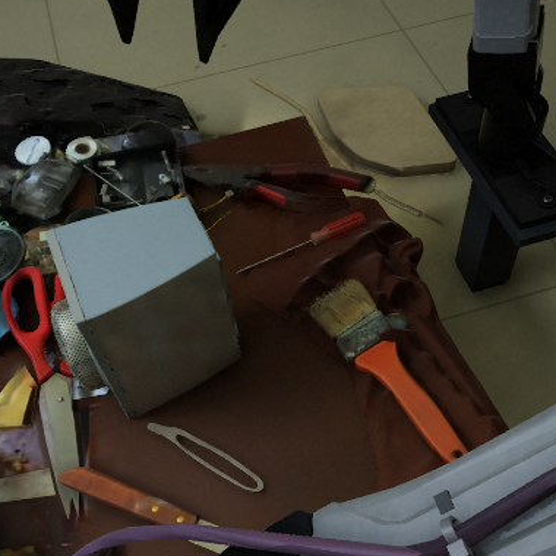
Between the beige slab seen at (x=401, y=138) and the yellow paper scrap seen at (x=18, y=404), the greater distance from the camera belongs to the beige slab.
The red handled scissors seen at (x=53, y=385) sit 66.5cm from the camera.
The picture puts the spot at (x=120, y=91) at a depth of 123.4cm.
